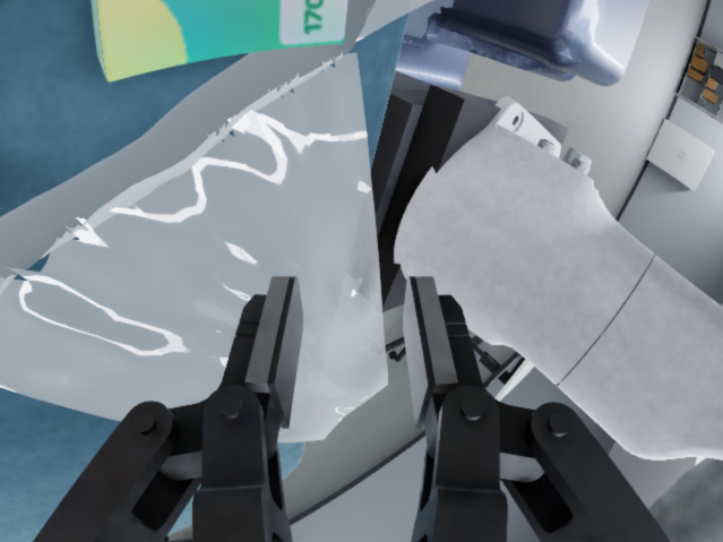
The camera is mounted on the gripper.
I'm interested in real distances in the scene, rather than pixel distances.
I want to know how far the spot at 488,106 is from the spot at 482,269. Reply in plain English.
Estimated: 104 mm.
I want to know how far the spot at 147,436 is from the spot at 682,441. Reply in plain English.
Estimated: 237 mm.
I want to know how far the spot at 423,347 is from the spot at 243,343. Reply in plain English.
Estimated: 43 mm.
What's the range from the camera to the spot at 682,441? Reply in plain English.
I'd estimate 142 mm.
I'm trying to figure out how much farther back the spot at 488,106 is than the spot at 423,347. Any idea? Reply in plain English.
Just about 136 mm.
